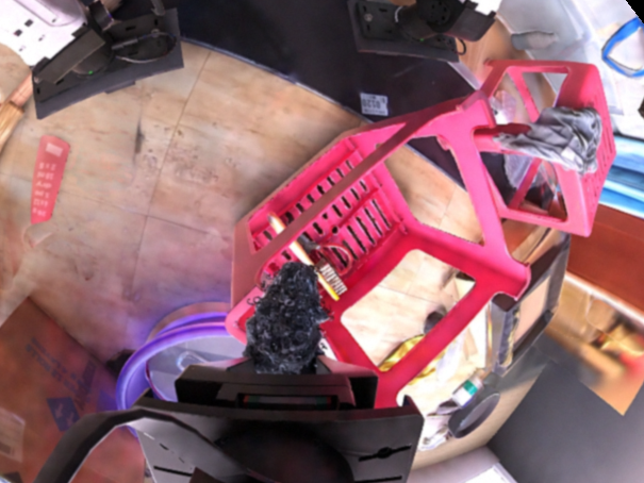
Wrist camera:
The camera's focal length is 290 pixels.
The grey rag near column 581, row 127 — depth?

Approximately 12.6 in

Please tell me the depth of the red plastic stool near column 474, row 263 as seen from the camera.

Approximately 18.3 in

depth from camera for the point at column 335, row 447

Approximately 3.0 in

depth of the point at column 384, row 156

Approximately 10.2 in

